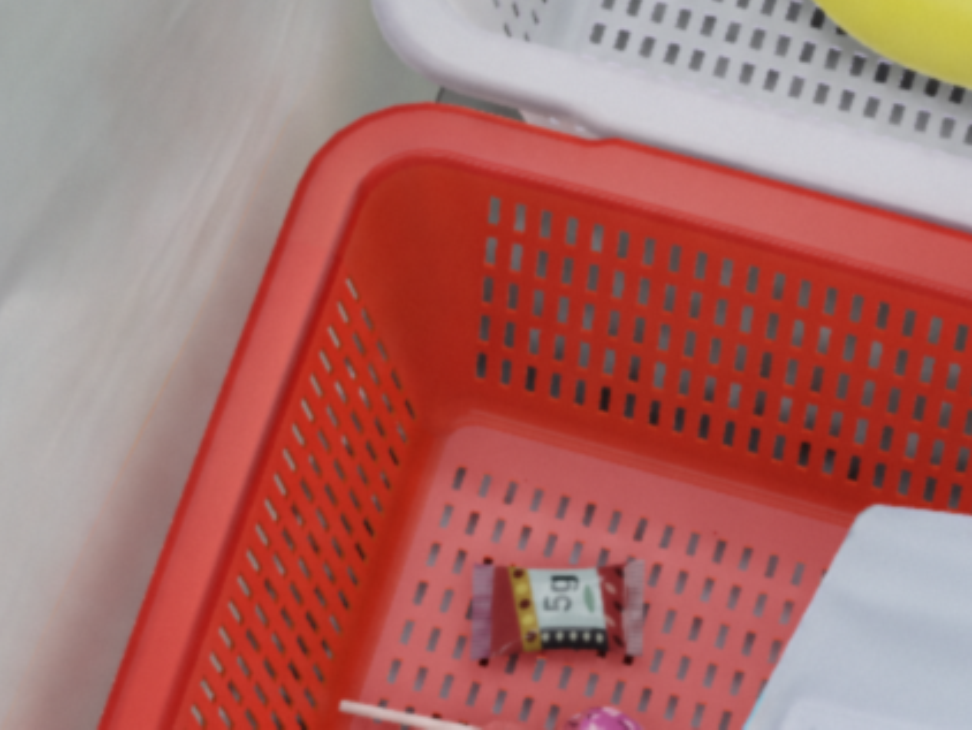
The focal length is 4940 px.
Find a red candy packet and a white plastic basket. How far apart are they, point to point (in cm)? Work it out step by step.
Red candy packet: pixel (576, 595), depth ≈ 134.6 cm
White plastic basket: pixel (443, 5), depth ≈ 132.7 cm
Gap in the image plane ≈ 16.4 cm
Depth gap = 134.6 - 132.7 = 1.9 cm
Distance = √(gap in the image plane² + depth gap²) = √(16.4² + 1.9²) = 16.5 cm
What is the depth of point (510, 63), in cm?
131.8
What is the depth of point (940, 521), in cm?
125.9
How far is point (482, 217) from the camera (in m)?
1.320
